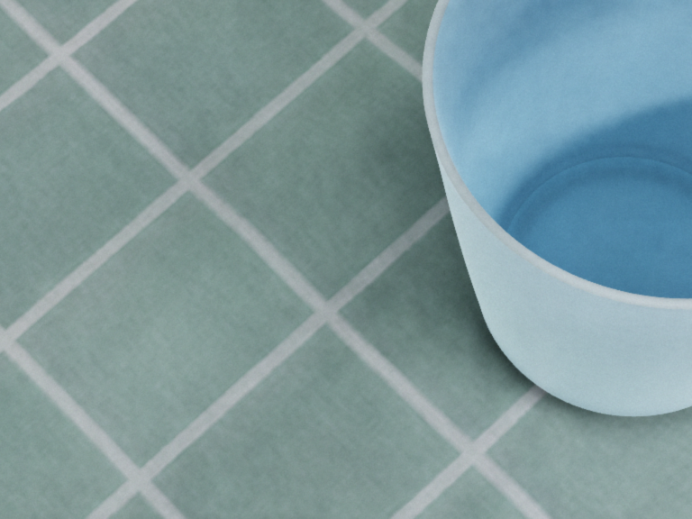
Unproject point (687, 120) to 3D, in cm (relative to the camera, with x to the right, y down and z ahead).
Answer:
(6.3, -2.6, 37.4)

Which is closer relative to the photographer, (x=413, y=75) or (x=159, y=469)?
(x=159, y=469)

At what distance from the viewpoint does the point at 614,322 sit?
0.995 feet

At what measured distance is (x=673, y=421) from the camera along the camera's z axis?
370 mm

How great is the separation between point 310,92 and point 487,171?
51 mm

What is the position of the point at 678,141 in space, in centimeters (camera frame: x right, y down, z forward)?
(6.3, -2.2, 38.0)

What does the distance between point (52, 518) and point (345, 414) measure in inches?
2.23

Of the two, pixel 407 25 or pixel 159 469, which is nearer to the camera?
pixel 159 469

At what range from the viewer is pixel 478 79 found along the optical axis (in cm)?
34.1

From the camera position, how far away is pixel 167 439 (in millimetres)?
372

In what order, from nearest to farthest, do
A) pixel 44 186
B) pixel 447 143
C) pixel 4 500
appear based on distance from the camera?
pixel 447 143, pixel 4 500, pixel 44 186

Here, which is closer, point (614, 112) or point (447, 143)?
point (447, 143)

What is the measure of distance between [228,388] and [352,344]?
0.025 m

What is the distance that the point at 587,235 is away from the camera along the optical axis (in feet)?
1.252

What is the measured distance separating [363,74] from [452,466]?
8.2cm

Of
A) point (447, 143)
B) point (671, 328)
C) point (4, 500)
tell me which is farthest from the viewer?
point (4, 500)

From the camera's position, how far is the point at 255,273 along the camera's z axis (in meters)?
0.383

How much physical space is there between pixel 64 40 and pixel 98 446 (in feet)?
0.285

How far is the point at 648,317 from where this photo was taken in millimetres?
297

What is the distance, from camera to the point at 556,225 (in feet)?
1.256

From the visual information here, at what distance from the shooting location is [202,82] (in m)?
0.402

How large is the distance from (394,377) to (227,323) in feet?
0.109

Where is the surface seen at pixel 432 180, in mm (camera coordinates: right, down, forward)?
(17, -15, 390)
